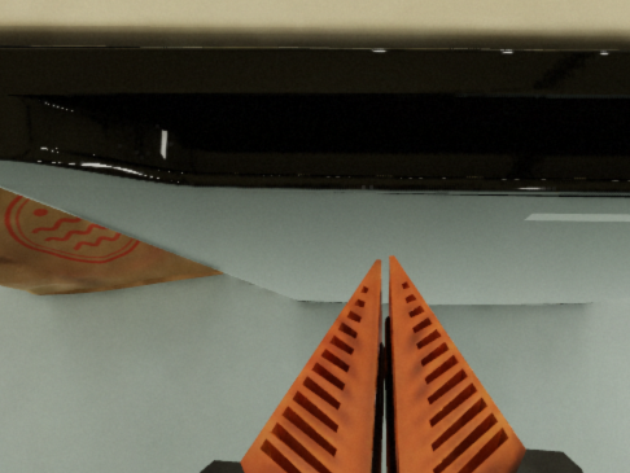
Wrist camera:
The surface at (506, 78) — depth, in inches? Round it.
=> 6 inches
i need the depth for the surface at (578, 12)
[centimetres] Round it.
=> 16 centimetres
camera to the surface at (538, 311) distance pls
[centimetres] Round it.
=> 93 centimetres
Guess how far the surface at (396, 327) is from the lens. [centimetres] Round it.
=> 10 centimetres
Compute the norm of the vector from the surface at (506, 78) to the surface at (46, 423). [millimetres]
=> 999 millimetres
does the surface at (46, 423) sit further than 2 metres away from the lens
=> no
